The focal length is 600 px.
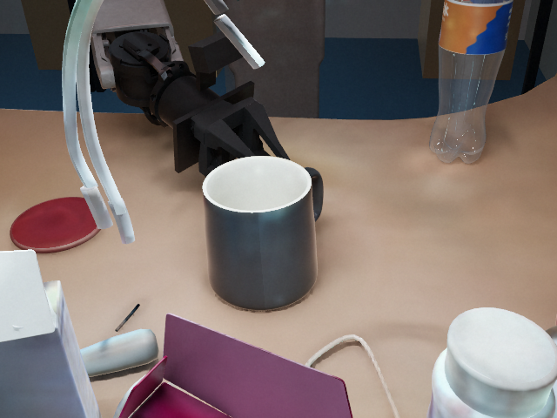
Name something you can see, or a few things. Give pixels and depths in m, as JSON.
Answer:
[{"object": "white cable", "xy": [362, 341], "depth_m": 0.456}, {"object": "clear water bottle", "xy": [462, 79], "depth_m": 0.631}, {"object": "dark grey mug", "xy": [259, 236], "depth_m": 0.456}, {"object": "light blue hairbrush", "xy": [117, 349], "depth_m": 0.436}]

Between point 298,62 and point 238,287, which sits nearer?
point 238,287

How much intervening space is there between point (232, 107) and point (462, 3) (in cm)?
24.8

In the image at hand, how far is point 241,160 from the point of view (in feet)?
1.68

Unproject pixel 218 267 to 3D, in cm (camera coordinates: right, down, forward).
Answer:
(-5.0, 4.8, 48.9)

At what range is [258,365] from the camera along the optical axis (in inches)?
9.52

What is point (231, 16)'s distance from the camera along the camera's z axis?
1047mm

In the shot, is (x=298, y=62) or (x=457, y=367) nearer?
(x=457, y=367)

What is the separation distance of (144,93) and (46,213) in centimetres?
16.5

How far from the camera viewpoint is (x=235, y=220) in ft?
1.48

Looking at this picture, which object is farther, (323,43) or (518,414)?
(323,43)

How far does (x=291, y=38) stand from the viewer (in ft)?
3.59

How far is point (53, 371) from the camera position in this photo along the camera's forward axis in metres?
0.32

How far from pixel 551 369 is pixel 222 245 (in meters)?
0.26

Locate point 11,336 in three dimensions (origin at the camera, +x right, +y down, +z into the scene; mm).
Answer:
(-134, 64, 297)

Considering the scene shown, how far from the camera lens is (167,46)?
0.65 meters

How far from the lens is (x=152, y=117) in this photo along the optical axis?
2.188 feet

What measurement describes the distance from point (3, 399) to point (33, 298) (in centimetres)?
6.9
